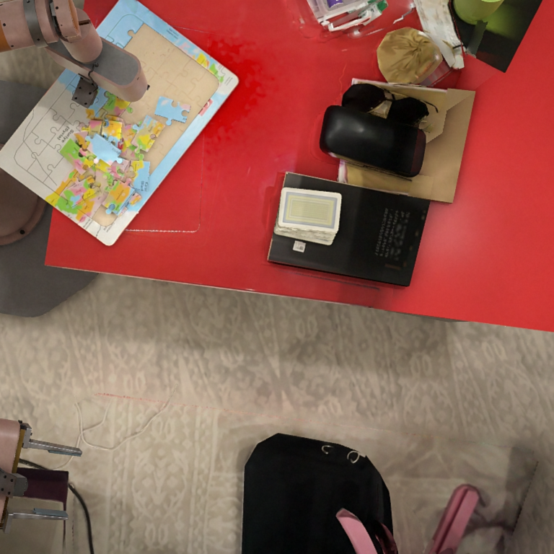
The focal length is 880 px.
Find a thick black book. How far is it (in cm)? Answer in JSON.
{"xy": [369, 249], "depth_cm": 130.7}
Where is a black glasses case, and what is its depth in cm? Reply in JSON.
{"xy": [389, 141], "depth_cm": 129.2}
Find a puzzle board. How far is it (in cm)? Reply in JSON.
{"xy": [164, 66], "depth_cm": 134.1}
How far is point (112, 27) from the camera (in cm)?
134.0
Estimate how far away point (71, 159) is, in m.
1.32
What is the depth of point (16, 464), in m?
1.13
